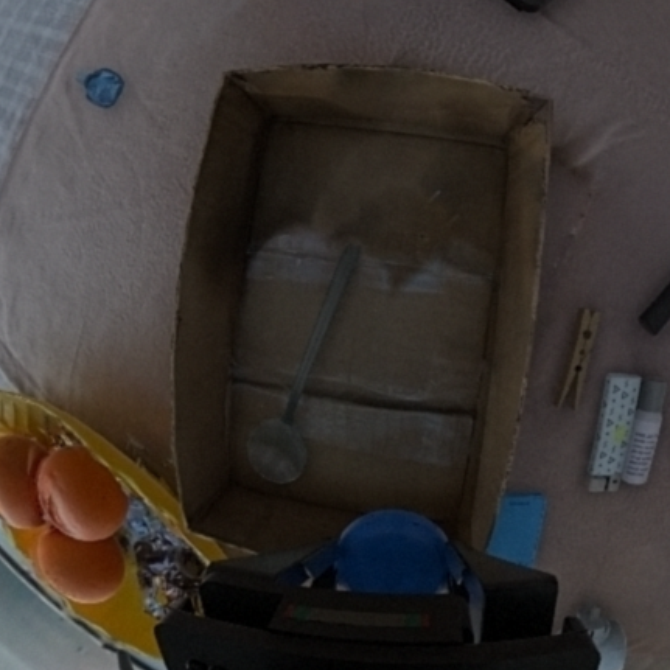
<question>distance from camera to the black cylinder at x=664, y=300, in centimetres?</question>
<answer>21.4 cm</answer>
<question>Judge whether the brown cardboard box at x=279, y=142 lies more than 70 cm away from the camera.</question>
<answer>no</answer>
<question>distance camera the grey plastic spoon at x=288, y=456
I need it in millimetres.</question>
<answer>287 mm</answer>
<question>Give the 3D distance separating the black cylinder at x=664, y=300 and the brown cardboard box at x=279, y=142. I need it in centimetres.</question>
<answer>26.8 cm</answer>
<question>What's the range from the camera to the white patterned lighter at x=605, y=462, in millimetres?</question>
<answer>239 mm</answer>
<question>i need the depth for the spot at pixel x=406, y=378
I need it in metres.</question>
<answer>0.265 m</answer>
